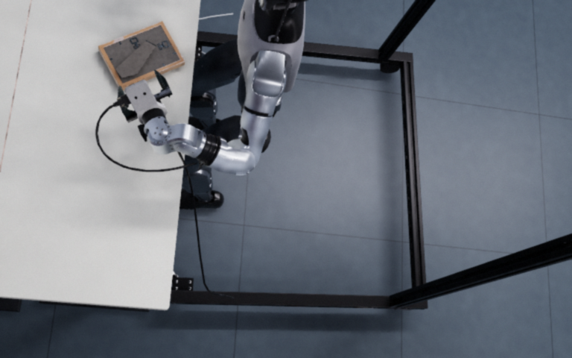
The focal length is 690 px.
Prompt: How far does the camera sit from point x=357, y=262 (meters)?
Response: Point x=357, y=262 lies at roughly 2.52 meters from the camera.

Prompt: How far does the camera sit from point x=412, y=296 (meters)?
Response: Point x=412, y=296 lies at roughly 2.16 meters from the camera.

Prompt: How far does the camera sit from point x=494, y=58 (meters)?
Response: Point x=494, y=58 lies at roughly 2.90 meters from the camera.

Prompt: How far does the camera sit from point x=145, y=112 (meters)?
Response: Point x=145, y=112 lies at roughly 1.48 meters from the camera.

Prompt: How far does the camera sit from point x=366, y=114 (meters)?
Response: Point x=366, y=114 lies at roughly 2.70 meters from the camera.

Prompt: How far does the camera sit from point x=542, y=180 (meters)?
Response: Point x=542, y=180 lies at roughly 2.79 meters from the camera.

